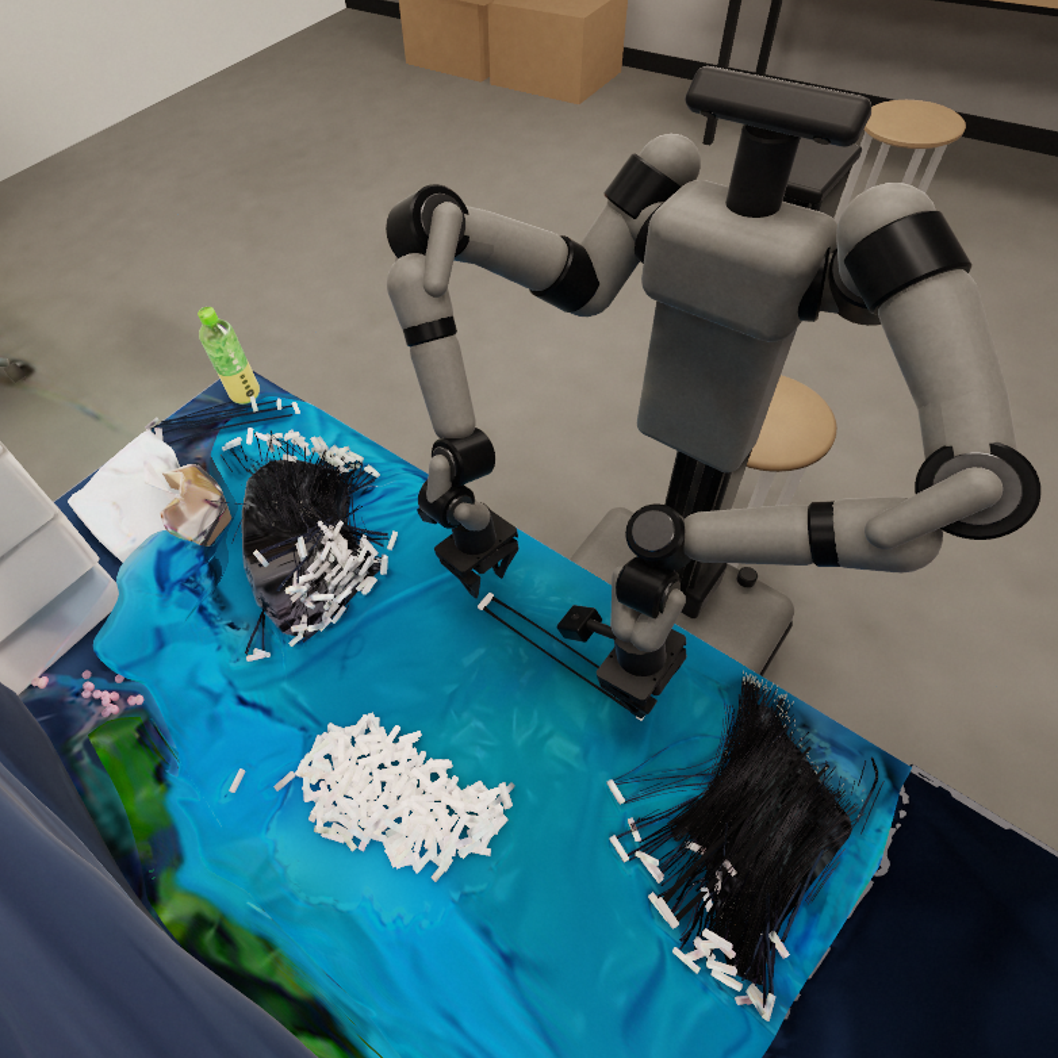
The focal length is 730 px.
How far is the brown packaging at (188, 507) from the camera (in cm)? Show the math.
Physical size ~ 10.5 cm
Opposite edges: (161, 517), (224, 496)
Size in pixels = sqrt((224 - 161)**2 + (517 - 496)**2) = 66 px
Distance from the camera = focal length * physical size / size in pixels = 730 * 10.5 / 66 = 116.1 cm
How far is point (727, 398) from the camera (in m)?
1.004
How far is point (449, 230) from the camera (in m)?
0.845
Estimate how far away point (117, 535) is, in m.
1.218
